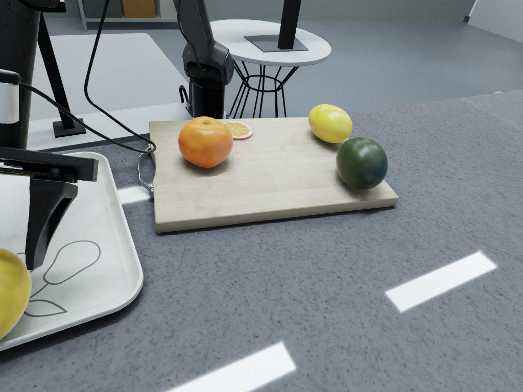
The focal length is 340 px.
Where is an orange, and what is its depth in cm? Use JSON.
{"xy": [204, 149], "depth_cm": 43.5}
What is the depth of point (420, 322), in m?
0.341
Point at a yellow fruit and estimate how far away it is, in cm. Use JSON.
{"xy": [325, 125], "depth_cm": 52.6}
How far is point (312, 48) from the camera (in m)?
1.487
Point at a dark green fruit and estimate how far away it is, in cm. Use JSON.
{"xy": [368, 158], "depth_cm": 43.1}
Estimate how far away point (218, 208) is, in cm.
40.9
